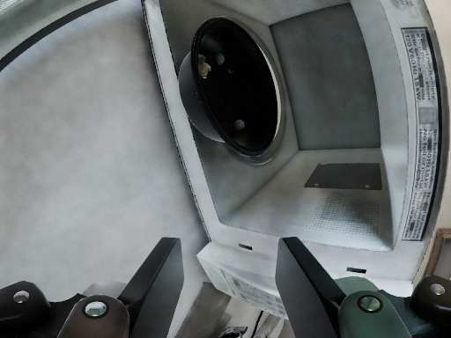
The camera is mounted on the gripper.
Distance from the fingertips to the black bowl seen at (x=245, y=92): 28.5 centimetres.
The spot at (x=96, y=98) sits 22.8 centimetres from the gripper's fingertips.
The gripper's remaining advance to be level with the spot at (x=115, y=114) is 14.9 centimetres.
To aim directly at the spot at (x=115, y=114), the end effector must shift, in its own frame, up.
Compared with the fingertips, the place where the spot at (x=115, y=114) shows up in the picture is higher.
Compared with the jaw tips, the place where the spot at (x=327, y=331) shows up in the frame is lower.
